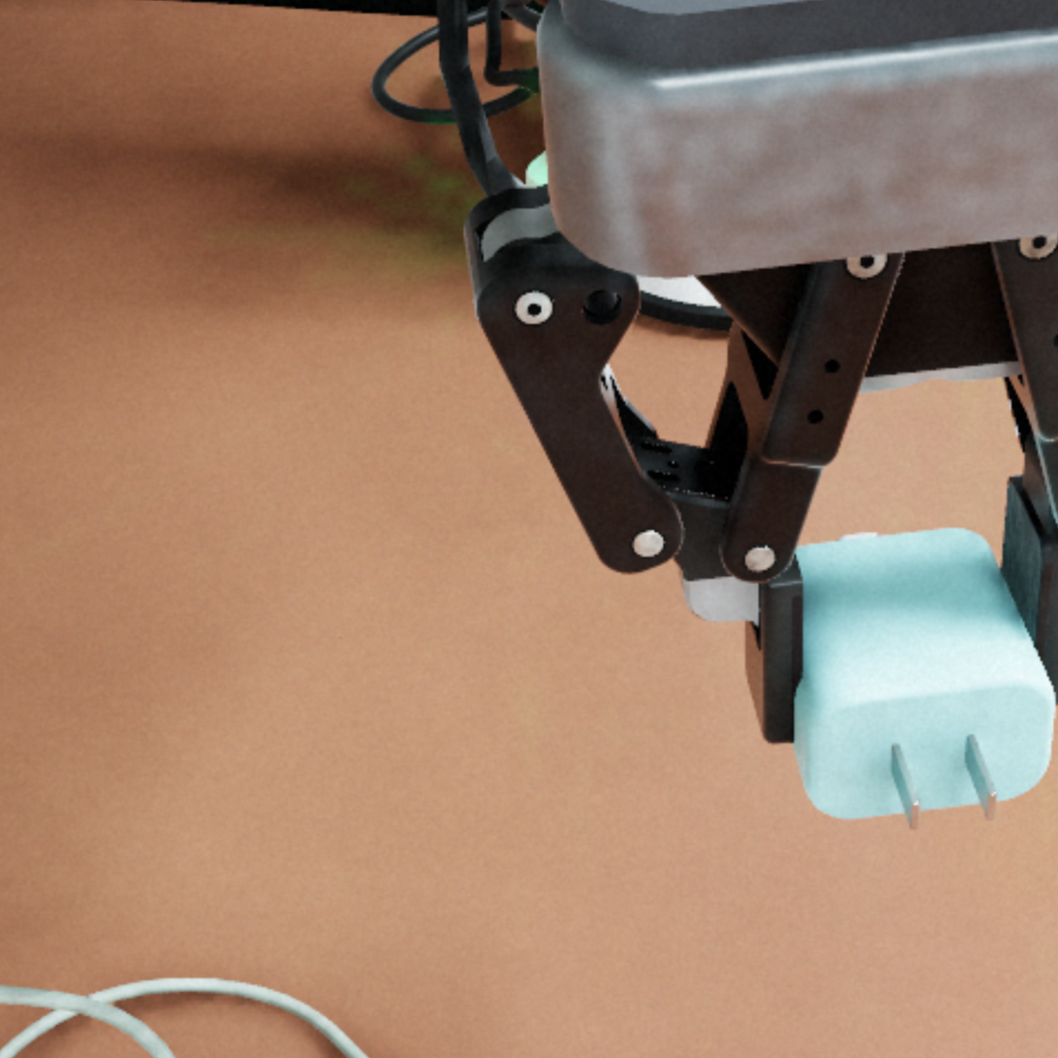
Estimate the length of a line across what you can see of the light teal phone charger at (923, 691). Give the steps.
Real span ≈ 5.1 cm
Endpoints: (923, 530), (923, 809)
Span in pixels = 809 − 530 = 279 px
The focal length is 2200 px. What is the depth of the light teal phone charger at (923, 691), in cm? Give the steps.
Distance from the camera = focal length × real span / span in pixels = 2200 × 5.1 / 279 = 40.2 cm
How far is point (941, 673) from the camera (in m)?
0.364
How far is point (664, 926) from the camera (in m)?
0.562
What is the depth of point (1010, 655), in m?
0.366
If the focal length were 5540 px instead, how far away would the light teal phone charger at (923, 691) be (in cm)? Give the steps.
Distance from the camera = focal length × real span / span in pixels = 5540 × 5.1 / 279 = 101.3 cm
